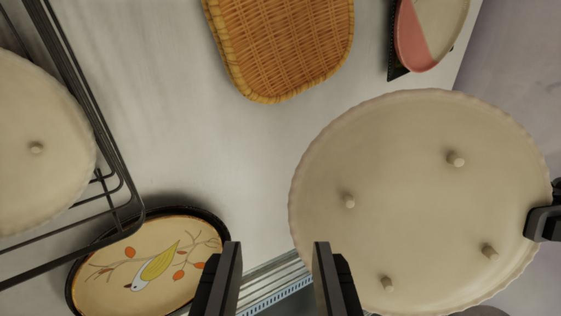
> how much left or right till im lined up with the dark wire dish rack at <39, 17>
Use cm. Tell me briefly.
Roughly 18.4cm left.
> How far is the surface at <129, 23> from where the fingertips are (cm)? Answer in a sentence.
Distance is 29.1cm.
> What is the forward (approach-axis) distance from the jaw tips to the dark wire dish rack at <39, 17> (cm)? Tell me briefly.
About 14.3cm, forward only.
> How much lateral travel brings the tool tip in line with the surface at <285, 127> (cm)? Tell me briefly.
Looks like 1.0cm right.
> Is the separation between the surface at <470, 117> and the tool tip below 7cm? Answer yes or no.
No.
> Is the surface at <285, 127> beyond where the jaws end up after a 70cm advance along their pointing direction? Answer yes or no.
No.
